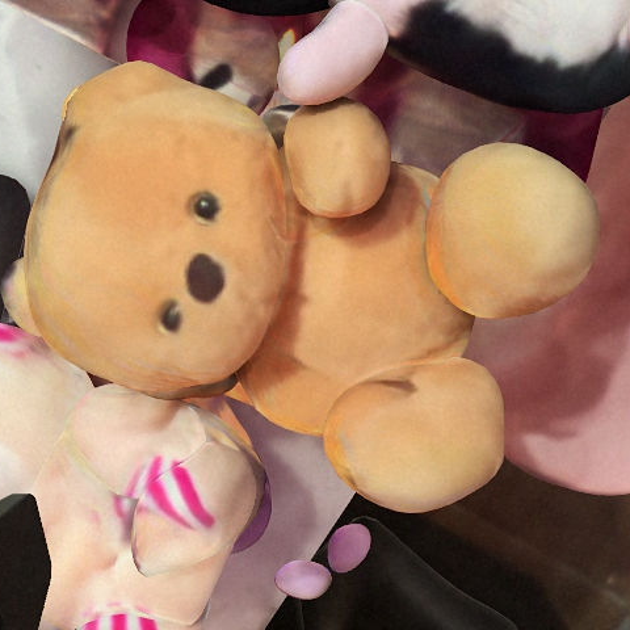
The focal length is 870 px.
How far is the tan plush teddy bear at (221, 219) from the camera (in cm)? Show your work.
True size ≈ 18.8 cm
Opposite edges: (55, 144), (471, 333)
Apparent size = √((471 − 55)² + (333 − 144)²) = 457 px
Distance = focal length × true size ÷ apparent size = 870 × 18.8 ÷ 457 = 35.8 cm
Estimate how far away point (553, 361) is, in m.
0.660
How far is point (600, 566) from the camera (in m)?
1.435
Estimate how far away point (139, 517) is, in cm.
37.1
